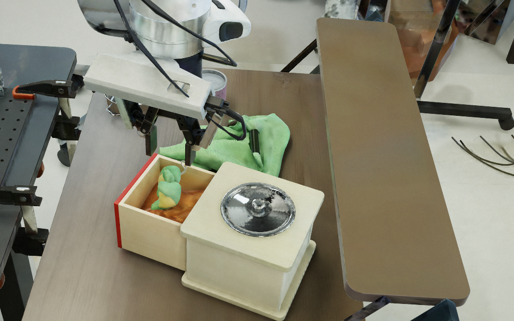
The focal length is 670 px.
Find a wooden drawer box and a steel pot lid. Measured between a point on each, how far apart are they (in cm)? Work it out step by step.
Wooden drawer box: pixel (247, 265), depth ≈ 85.1 cm
Steel pot lid: pixel (253, 210), depth ≈ 88.0 cm
Gap in the image plane ≈ 6.7 cm
Depth gap = 88.0 − 85.1 = 2.9 cm
Straight-line distance = √(gap in the image plane² + depth gap²) = √(6.7² + 2.9²) = 7.3 cm
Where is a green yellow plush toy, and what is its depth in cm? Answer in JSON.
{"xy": [168, 192], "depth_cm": 89.5}
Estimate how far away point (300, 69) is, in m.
2.59
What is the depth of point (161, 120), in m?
1.19
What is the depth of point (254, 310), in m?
0.89
